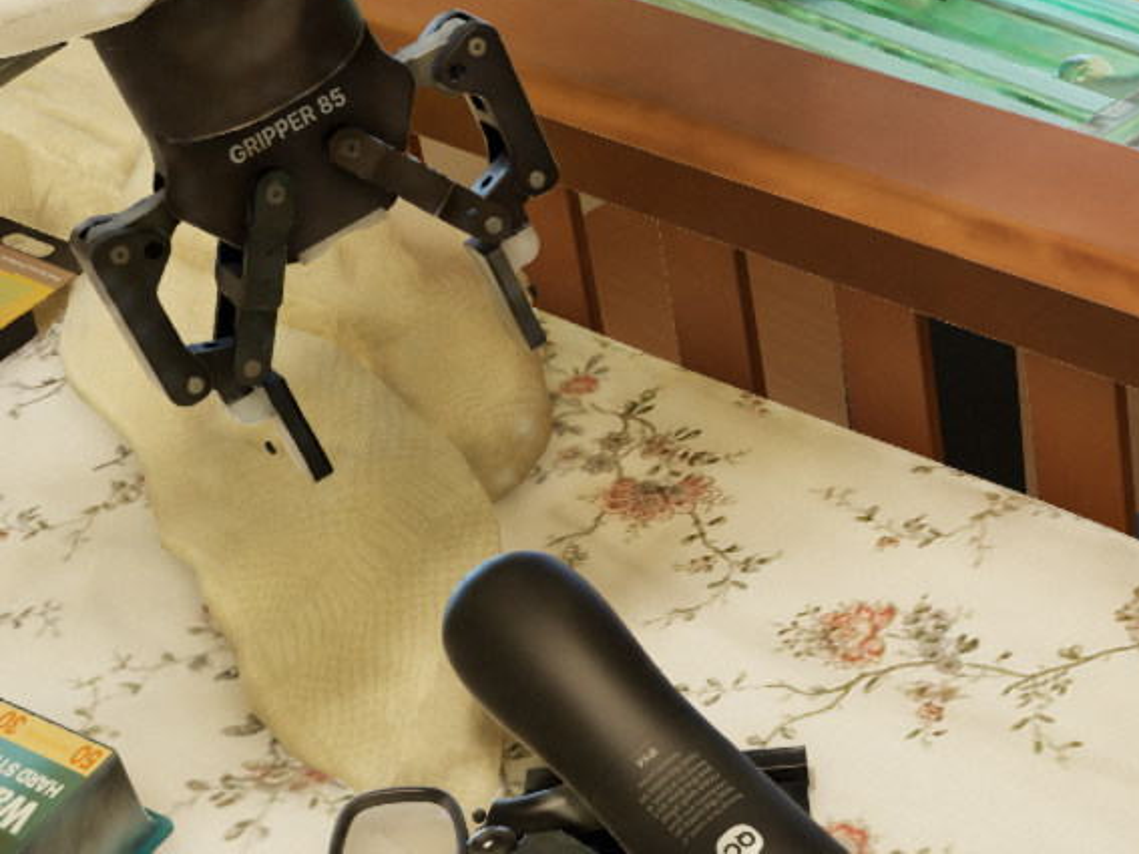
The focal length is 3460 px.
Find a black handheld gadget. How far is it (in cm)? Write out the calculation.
Location: (507, 611)
Edges: (575, 793), (679, 693)
Span in pixels = √((679 − 575)² + (793 − 693)²) = 144 px
True span ≈ 4.4 cm
Distance = focal length × true span ÷ span in pixels = 3460 × 4.4 ÷ 144 = 105.7 cm
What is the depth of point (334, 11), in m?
1.001
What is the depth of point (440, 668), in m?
1.138
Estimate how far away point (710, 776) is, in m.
1.041
